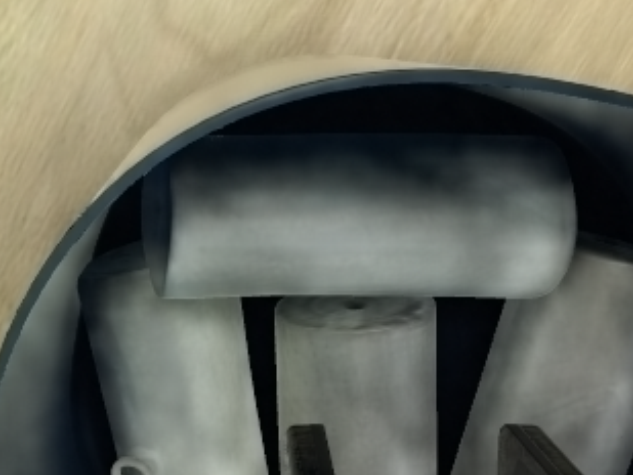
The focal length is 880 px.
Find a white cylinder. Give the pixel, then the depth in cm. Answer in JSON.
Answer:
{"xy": [447, 213], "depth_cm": 16.2}

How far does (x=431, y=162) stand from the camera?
0.164m

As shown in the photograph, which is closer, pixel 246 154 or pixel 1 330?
pixel 246 154

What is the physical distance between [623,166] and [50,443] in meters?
0.128

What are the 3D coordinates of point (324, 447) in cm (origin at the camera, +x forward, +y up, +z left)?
(15.1, -3.6, -0.1)

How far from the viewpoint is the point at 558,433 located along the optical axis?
0.183 m

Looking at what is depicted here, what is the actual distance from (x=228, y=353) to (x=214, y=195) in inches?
1.68

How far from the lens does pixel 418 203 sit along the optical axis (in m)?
0.160

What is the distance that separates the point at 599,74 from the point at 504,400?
0.243 ft

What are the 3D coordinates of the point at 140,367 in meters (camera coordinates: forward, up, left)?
(0.167, -0.025, 0.034)

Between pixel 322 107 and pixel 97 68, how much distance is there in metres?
0.049

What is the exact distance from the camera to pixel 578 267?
17.8cm

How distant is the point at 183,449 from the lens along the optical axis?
0.171 metres

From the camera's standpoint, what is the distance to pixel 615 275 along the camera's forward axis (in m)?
0.176

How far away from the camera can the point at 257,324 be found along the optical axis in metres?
0.199

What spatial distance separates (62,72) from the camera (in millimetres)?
186

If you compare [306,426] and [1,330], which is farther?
[1,330]
